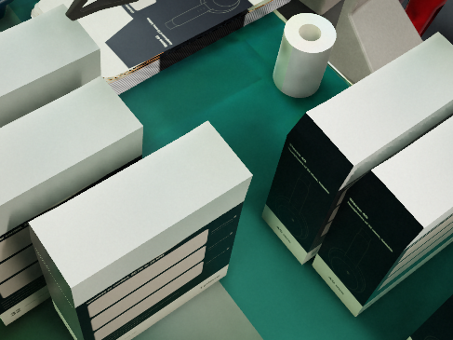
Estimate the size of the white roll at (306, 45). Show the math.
Physical size: about 14.4 cm
Edges: (290, 95), (316, 14)
Apparent size = sqrt((316 - 290)^2 + (95 - 14)^2) = 85 px
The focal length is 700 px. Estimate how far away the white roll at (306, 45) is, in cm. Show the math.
Distance = focal length * physical size / apparent size = 700 * 14.4 / 85 = 118.6 cm
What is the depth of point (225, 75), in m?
1.203
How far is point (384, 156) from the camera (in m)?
0.839
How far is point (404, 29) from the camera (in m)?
1.778
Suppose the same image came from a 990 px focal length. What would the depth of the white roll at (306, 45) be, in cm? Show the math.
Distance = focal length * physical size / apparent size = 990 * 14.4 / 85 = 167.7 cm
